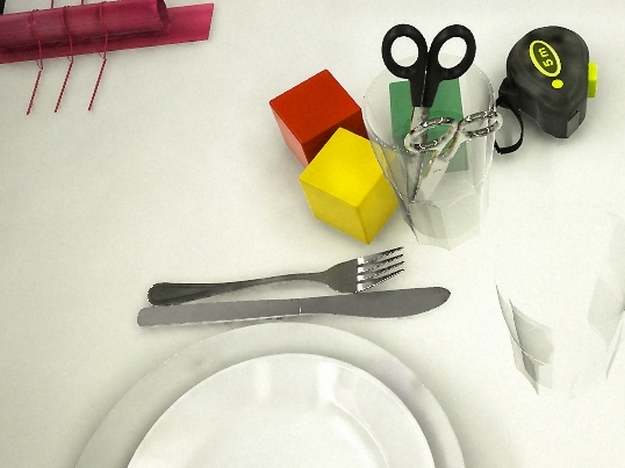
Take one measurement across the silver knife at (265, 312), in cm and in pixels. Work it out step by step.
Actual size: about 21.2 cm
Edges: (137, 322), (447, 299)
Size in the image = sqrt((447 - 137)^2 + (322 - 299)^2) = 311 px
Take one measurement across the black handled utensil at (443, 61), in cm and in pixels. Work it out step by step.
Actual size: about 4.7 cm
Edges: (402, 78), (476, 49)
Size in the image = sqrt((476 - 402)^2 + (78 - 49)^2) = 79 px
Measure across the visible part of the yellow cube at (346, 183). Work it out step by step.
Actual size: about 6.7 cm
Edges: (313, 158), (390, 215)
Size in the image = sqrt((390 - 313)^2 + (215 - 158)^2) = 96 px
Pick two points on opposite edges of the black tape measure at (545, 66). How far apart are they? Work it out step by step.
Actual size: about 7.9 cm
Edges: (544, 132), (547, 26)
Size in the image = sqrt((547 - 544)^2 + (132 - 26)^2) = 106 px
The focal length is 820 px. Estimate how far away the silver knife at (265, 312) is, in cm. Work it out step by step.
Depth = focal length * actual size / size in the image = 820 * 21.2 / 311 = 55.9 cm
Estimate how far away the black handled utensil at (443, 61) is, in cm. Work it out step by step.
Depth = focal length * actual size / size in the image = 820 * 4.7 / 79 = 48.8 cm
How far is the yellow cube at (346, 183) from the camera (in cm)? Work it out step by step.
Depth = focal length * actual size / size in the image = 820 * 6.7 / 96 = 57.2 cm
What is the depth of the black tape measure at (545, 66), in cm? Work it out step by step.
Depth = focal length * actual size / size in the image = 820 * 7.9 / 106 = 61.1 cm
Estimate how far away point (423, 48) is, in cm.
46.8
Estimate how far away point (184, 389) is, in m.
0.516
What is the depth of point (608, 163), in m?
0.587
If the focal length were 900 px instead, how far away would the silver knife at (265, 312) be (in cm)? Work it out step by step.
Depth = focal length * actual size / size in the image = 900 * 21.2 / 311 = 61.4 cm
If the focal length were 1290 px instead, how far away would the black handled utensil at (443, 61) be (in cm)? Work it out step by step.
Depth = focal length * actual size / size in the image = 1290 * 4.7 / 79 = 76.7 cm
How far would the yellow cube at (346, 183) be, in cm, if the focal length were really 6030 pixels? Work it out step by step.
Depth = focal length * actual size / size in the image = 6030 * 6.7 / 96 = 420.8 cm
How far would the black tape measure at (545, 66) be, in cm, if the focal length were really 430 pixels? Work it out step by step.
Depth = focal length * actual size / size in the image = 430 * 7.9 / 106 = 32.0 cm
